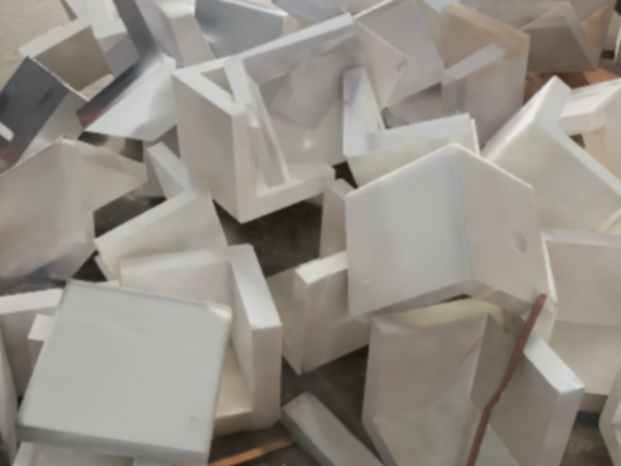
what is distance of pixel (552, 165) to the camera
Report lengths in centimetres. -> about 91.1 centimetres
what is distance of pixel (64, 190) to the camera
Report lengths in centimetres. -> about 93.7 centimetres
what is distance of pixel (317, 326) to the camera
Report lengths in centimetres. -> about 83.7 centimetres
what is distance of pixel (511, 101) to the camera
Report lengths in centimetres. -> about 108.7 centimetres
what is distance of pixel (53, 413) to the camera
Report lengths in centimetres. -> about 59.3 centimetres
